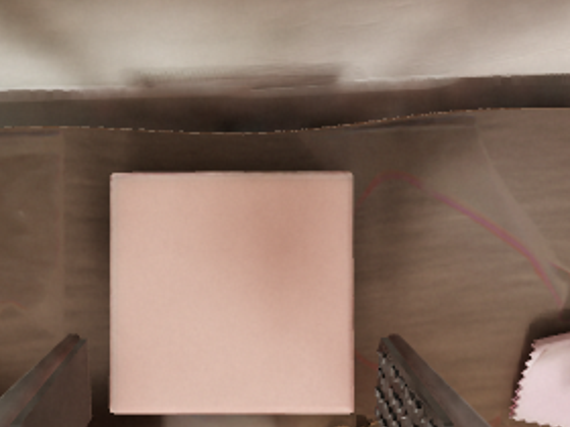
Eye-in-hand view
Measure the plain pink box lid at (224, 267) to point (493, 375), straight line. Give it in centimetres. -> 10.8 centimetres
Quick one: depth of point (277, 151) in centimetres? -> 19.7 centimetres
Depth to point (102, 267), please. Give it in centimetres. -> 18.9 centimetres
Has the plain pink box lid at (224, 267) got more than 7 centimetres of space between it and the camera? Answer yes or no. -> yes
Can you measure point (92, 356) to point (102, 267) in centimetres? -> 3.2 centimetres
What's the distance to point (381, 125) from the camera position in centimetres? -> 20.1 centimetres
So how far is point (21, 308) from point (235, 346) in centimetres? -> 8.3 centimetres
